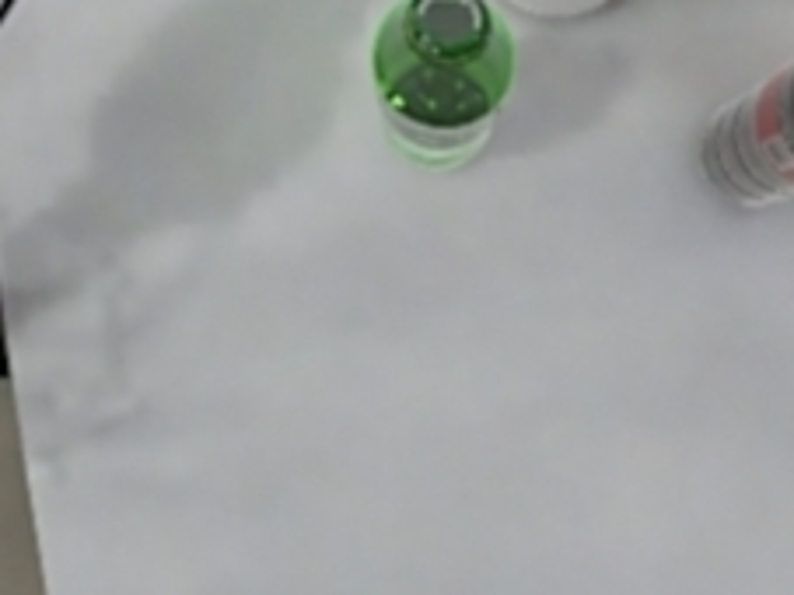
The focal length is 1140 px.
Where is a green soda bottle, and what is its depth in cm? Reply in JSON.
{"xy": [421, 54], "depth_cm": 40.7}
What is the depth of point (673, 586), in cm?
61.9
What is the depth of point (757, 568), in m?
0.611
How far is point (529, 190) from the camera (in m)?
0.621
